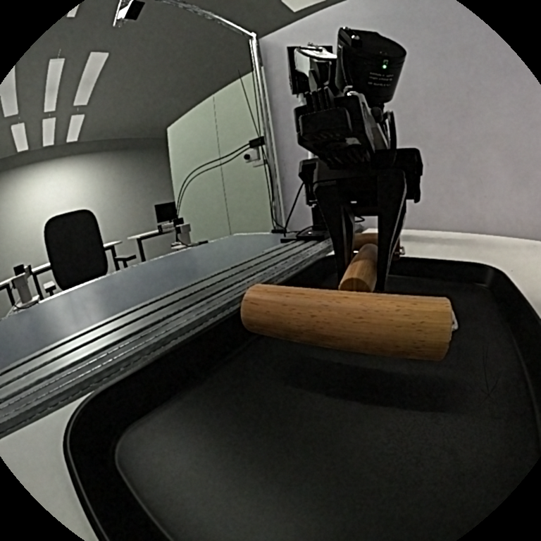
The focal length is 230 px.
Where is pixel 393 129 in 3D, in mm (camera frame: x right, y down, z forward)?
(78, -90, 109)

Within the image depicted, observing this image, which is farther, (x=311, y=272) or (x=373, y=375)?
(x=311, y=272)

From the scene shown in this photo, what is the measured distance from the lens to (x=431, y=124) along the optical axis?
438mm

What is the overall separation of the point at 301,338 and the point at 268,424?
49mm

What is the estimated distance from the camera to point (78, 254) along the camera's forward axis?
1.201 m

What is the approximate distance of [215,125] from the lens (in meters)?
1.414

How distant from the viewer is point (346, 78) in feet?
0.403

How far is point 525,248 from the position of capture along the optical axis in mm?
272

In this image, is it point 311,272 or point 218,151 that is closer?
point 311,272

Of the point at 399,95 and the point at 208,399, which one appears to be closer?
the point at 208,399

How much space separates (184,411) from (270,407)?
5.0cm

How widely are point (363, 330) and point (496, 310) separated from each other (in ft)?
0.598

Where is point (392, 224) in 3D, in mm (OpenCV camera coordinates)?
(83, -31, 136)

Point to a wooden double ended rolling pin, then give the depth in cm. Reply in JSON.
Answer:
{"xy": [261, 314], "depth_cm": 11.4}

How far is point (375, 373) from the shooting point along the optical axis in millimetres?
118

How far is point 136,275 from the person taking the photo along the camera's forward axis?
20.97 inches

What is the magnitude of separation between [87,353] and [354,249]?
0.925 ft

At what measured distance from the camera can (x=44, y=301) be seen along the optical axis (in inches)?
16.15
